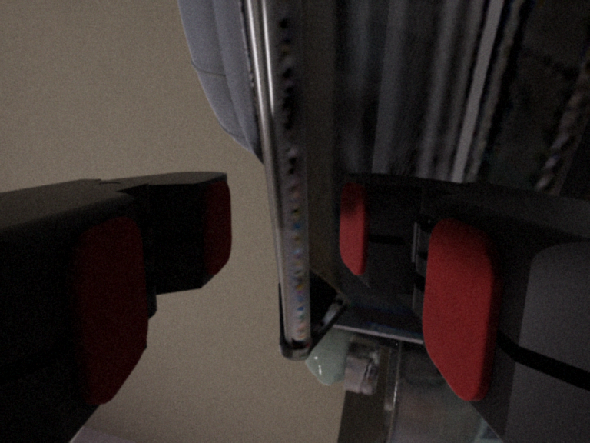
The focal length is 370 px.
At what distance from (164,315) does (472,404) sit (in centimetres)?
110.2

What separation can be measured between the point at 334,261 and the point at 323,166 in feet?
0.228

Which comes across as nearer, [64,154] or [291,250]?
[291,250]

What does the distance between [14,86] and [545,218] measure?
92.3cm

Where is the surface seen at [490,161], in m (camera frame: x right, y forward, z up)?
(0.092, 0.176, 0.028)

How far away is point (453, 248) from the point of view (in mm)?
77

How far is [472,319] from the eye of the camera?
6.9cm

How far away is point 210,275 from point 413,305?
0.242 feet

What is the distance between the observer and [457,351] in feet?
0.247

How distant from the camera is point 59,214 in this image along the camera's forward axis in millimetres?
65

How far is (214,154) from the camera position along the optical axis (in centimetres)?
69.7

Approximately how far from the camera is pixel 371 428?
65.9cm

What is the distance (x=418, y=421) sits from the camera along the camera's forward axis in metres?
0.407

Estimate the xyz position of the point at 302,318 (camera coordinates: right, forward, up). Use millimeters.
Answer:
(4, 215, -55)

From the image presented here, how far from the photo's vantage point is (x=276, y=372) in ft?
3.581

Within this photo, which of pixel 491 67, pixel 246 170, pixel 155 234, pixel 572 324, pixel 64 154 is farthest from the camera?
pixel 64 154

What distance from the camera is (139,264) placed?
0.086 meters

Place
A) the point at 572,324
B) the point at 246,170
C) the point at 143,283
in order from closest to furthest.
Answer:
the point at 572,324, the point at 143,283, the point at 246,170

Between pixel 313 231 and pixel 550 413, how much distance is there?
17.7 centimetres

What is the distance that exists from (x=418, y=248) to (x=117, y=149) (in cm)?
76.2

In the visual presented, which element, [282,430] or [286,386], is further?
[282,430]

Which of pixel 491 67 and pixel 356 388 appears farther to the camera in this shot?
pixel 356 388

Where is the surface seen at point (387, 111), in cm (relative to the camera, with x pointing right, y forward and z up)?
(4.4, 17.6, 5.1)
